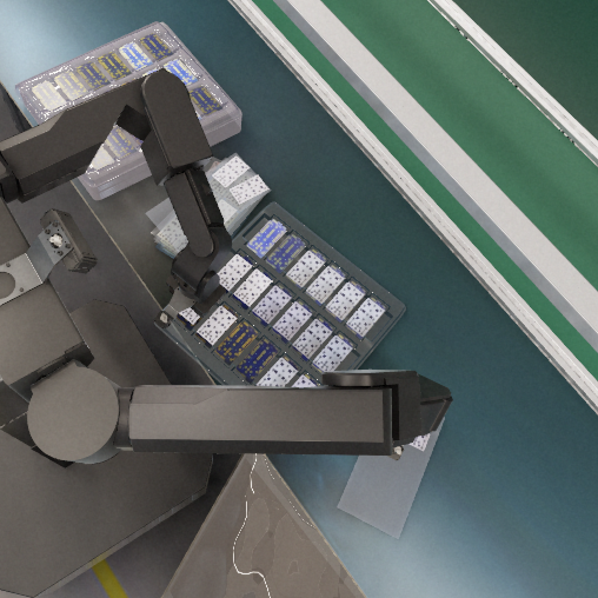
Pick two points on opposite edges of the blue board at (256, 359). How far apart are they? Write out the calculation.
Physical size ~ 9.0 cm
Endpoints: (242, 376), (271, 343)
Apparent size = sqrt((271 - 242)**2 + (376 - 343)**2) = 44 px
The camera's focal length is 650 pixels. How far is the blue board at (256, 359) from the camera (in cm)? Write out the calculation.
Distance = focal length * physical size / apparent size = 650 * 9.0 / 44 = 133.0 cm
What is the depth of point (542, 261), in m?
0.573
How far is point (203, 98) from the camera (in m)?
1.475
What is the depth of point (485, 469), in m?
1.276
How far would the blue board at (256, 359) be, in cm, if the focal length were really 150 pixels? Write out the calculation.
Distance = focal length * physical size / apparent size = 150 * 9.0 / 44 = 30.7 cm
